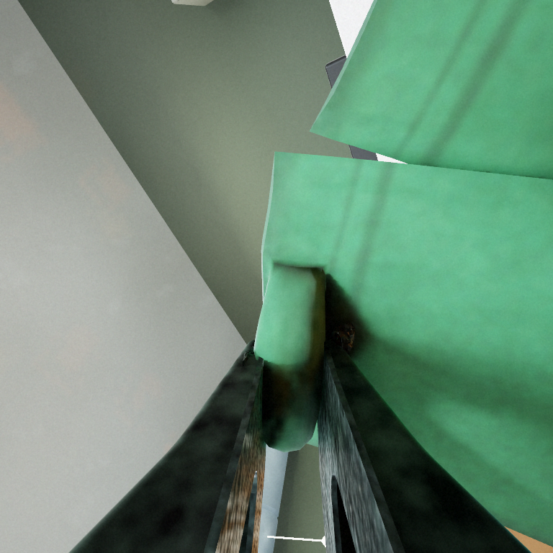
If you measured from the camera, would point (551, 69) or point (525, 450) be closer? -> Point (551, 69) is nearer.
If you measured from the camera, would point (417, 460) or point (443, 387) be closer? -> Point (417, 460) is nearer.
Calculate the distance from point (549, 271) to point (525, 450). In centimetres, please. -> Around 3.9 centimetres, point to point.
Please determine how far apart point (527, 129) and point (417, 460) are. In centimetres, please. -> It comes to 4.5 centimetres.
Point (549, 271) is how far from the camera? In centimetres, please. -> The camera is 4.8 centimetres from point (549, 271).
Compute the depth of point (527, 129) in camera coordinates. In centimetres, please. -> About 4.5 centimetres.
